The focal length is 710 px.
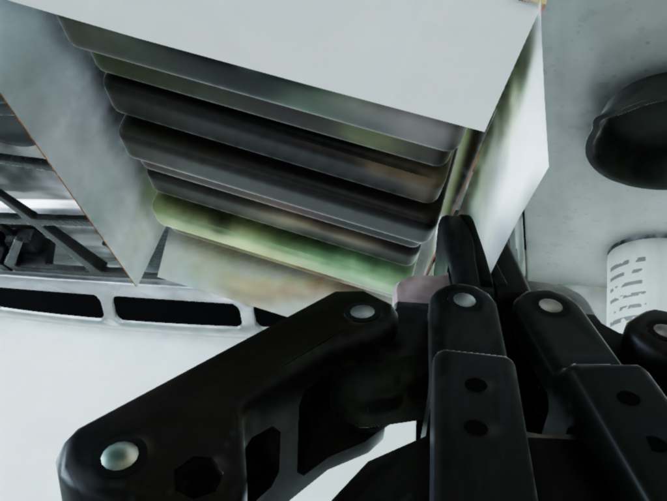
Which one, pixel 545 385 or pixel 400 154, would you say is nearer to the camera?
pixel 545 385

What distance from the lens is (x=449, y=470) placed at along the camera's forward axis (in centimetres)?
8.1

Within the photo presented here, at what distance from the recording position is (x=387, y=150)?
14.9cm

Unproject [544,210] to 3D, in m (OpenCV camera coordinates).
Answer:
(0.155, -0.029, 0.521)

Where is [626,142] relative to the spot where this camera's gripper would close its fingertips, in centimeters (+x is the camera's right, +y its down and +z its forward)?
(14.5, -6.6, 25.5)

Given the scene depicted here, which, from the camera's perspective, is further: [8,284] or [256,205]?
[8,284]

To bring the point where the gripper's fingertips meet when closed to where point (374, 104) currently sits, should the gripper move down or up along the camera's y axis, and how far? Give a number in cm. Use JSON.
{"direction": "up", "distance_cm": 2.7}

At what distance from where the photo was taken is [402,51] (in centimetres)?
10.6

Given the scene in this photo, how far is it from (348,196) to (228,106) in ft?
0.114

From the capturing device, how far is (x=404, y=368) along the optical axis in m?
0.120

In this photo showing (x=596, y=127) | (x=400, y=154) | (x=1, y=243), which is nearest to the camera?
(x=400, y=154)

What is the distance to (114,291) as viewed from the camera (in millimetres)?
685

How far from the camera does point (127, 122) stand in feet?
0.560

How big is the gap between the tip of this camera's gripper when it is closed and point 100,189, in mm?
93

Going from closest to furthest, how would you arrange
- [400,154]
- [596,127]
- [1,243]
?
[400,154], [596,127], [1,243]

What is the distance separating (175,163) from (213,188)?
0.067ft

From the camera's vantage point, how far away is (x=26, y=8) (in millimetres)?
130

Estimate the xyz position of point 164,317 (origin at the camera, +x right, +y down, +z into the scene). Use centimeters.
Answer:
(-16.3, 6.4, 68.3)

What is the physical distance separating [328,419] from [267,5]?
7.1cm

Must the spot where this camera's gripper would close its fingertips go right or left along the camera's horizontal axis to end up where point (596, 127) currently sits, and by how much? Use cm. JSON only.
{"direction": "right", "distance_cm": 11.2}

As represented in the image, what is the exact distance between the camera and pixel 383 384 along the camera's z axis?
0.120 meters

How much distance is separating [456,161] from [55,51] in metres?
0.141

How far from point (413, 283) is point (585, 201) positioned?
398 millimetres

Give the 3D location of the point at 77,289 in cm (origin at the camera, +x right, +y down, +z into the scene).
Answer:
(-25.2, 3.9, 69.8)

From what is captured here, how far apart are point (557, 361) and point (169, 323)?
610 millimetres

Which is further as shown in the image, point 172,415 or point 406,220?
point 406,220

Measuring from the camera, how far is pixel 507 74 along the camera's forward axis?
10.5 centimetres
